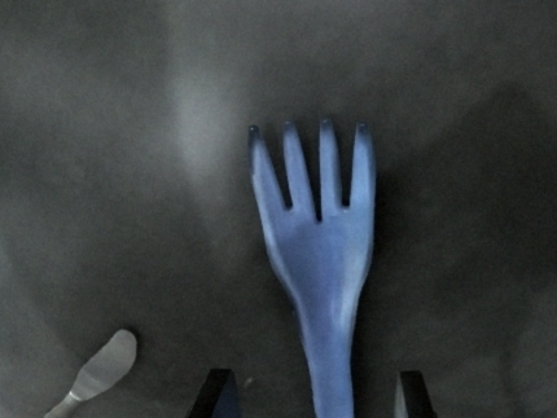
**Along the viewing direction, how far away is the blue utensil at (301, 255)?**
10.3cm

**Depth to the surface at (183, 370), please.**
15.5cm

**Looking at this photo, what's the depth of the thin utensil at (114, 356)?**
15.4cm

